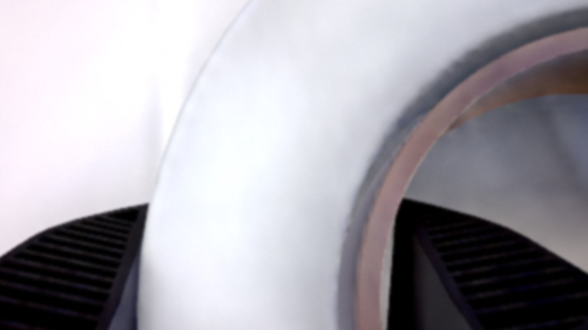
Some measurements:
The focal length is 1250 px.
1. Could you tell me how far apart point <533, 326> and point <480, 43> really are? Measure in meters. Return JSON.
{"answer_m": 0.048}
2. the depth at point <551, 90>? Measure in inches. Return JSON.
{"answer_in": 8.3}
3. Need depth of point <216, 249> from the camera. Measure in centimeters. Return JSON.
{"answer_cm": 17.2}
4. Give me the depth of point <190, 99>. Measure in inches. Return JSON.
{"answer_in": 6.9}
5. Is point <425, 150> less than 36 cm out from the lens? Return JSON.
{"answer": true}
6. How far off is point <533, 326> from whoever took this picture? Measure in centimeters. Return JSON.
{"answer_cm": 15.0}
